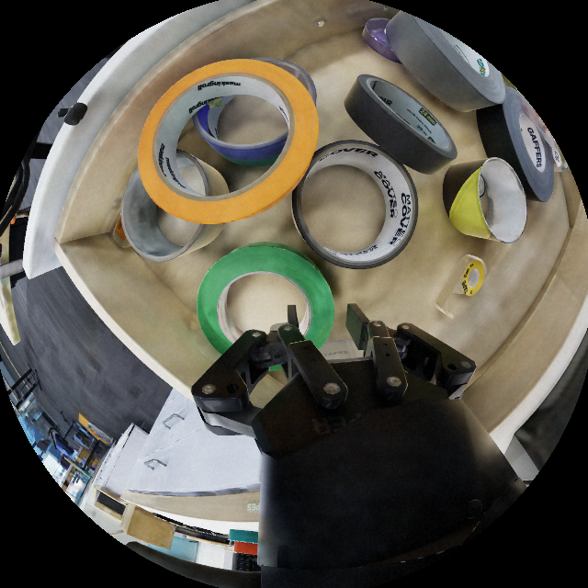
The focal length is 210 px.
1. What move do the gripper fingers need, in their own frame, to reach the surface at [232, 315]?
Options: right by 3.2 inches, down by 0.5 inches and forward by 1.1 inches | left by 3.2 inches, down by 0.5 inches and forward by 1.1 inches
left by 3.2 inches, down by 0.5 inches and forward by 1.1 inches
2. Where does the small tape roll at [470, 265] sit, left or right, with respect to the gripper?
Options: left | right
right
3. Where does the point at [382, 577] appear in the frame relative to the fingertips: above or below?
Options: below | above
below
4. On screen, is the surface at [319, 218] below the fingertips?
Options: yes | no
no
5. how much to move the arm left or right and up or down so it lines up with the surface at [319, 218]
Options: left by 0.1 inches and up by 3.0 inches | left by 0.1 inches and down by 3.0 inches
left by 0.1 inches and up by 3.0 inches
